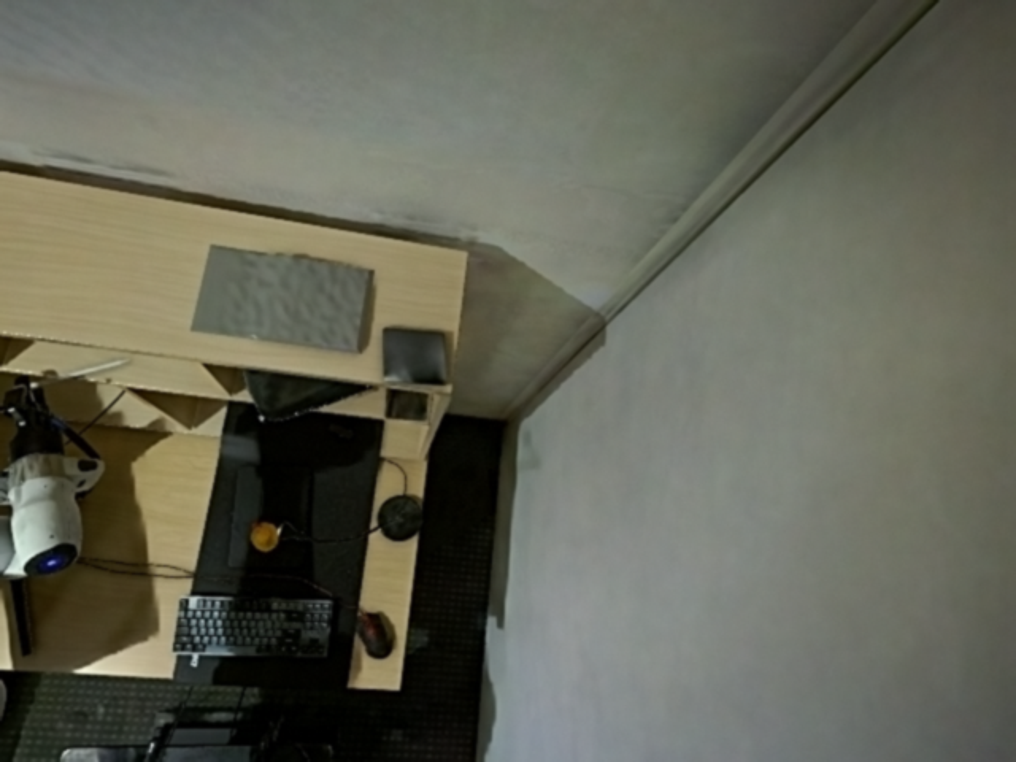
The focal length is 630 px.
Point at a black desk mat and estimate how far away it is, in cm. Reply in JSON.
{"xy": [254, 443], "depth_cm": 163.6}
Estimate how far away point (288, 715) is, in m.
2.170
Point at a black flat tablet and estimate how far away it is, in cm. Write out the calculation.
Position in the image: (261, 502)
Edges: (233, 514), (306, 519)
Span in pixels = √((306 - 233)² + (519 - 514)²) = 73 px
Real span ≈ 17.8 cm
Distance from the camera = focal length · real span / span in pixels = 630 · 17.8 / 73 = 153.6 cm
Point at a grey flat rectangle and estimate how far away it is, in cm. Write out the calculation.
Position in the image: (280, 283)
Edges: (200, 287), (368, 311)
Span in pixels = √((368 - 200)² + (311 - 287)²) = 170 px
Real span ≈ 25.7 cm
Distance from the camera = focal length · real span / span in pixels = 630 · 25.7 / 170 = 95.2 cm
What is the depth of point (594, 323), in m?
1.454
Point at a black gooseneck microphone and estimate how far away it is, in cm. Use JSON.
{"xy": [404, 527], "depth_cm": 165.4}
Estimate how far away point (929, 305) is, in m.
0.555
